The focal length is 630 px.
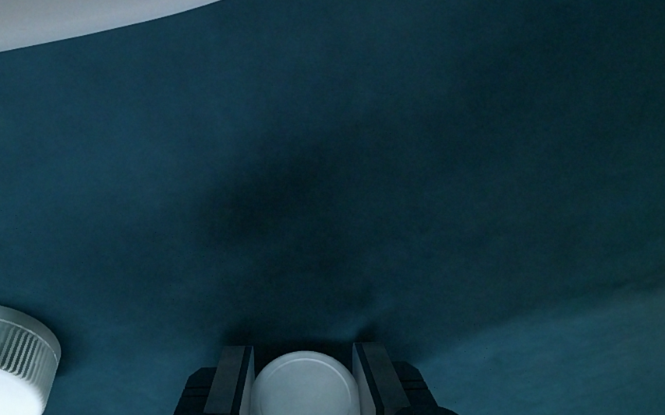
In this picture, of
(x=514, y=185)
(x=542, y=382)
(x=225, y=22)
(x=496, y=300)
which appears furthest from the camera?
(x=542, y=382)

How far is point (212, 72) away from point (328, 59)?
0.063ft

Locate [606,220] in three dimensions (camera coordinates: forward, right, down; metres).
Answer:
(0.132, 0.057, 0.003)

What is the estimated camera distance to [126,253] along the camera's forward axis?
5.08 inches

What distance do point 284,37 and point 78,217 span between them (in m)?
0.056

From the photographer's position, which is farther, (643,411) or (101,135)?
(643,411)

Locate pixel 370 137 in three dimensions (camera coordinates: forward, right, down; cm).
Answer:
(11.3, 0.7, -1.3)

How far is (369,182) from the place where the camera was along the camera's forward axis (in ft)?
0.395

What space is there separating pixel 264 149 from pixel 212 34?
2.4 centimetres

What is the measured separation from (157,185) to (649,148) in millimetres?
93

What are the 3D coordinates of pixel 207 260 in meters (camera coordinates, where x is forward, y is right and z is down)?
(0.132, -0.026, 0.011)

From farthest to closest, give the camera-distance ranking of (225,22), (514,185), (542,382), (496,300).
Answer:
(542,382) > (496,300) > (514,185) > (225,22)

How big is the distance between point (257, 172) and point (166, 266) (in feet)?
0.106

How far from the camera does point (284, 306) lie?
0.144m

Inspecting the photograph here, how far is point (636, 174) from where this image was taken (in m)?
0.124

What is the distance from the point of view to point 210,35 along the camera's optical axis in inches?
3.85

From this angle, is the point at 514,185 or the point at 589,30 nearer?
the point at 589,30

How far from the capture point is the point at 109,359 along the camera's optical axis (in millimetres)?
153

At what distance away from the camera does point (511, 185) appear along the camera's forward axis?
123 mm

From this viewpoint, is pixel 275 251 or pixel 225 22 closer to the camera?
pixel 225 22

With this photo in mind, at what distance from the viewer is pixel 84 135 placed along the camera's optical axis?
0.109m

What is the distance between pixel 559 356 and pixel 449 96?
8.9 centimetres

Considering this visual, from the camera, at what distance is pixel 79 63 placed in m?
0.099
